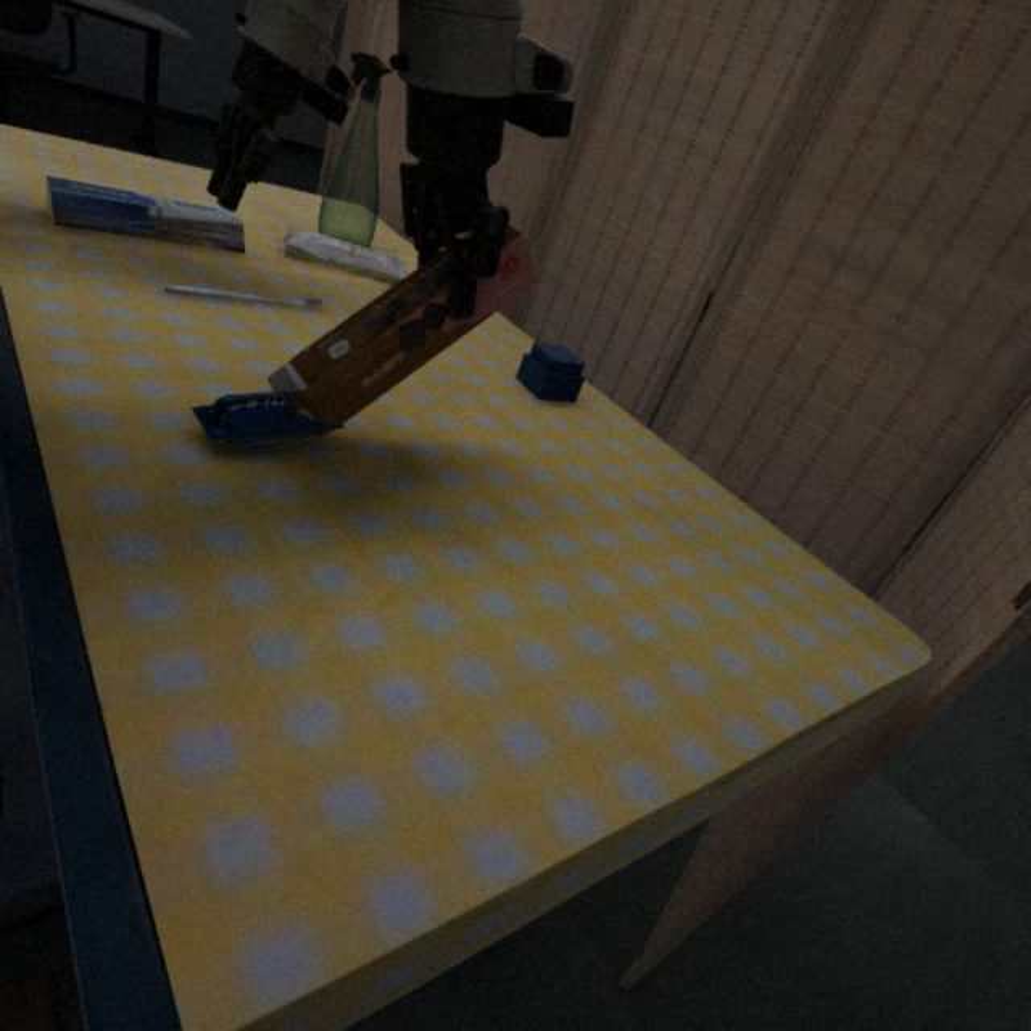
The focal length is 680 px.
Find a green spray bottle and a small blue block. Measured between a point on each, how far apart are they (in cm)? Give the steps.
Green spray bottle: pixel (335, 219), depth ≈ 115.1 cm
Small blue block: pixel (537, 368), depth ≈ 90.1 cm
Gap in the image plane ≈ 45.3 cm
Depth gap = 115.1 - 90.1 = 25.0 cm
Distance = √(gap in the image plane² + depth gap²) = √(45.3² + 25.0²) = 51.7 cm
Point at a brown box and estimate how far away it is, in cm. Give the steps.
Position in the image: (413, 311)
Edge pixels: (383, 293), (431, 359)
Size in the image = √((431 - 383)² + (359 - 293)²) = 82 px
True size ≈ 7.0 cm
Distance from the camera = focal length · true size / size in the image = 680 · 7.0 / 82 = 58.0 cm
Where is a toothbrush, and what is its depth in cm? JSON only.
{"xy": [303, 303], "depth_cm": 89.6}
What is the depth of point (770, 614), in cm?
64.2
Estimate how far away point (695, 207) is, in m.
1.23
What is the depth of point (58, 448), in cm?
50.1
